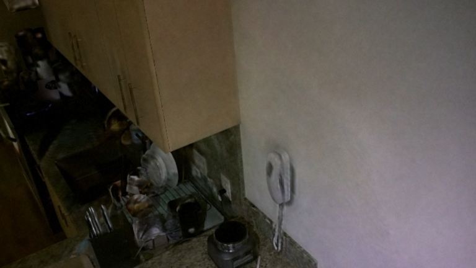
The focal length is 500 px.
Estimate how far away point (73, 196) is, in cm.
254.4
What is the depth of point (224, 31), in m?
1.684
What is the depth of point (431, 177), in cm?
116.2
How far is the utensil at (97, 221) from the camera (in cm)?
193.5
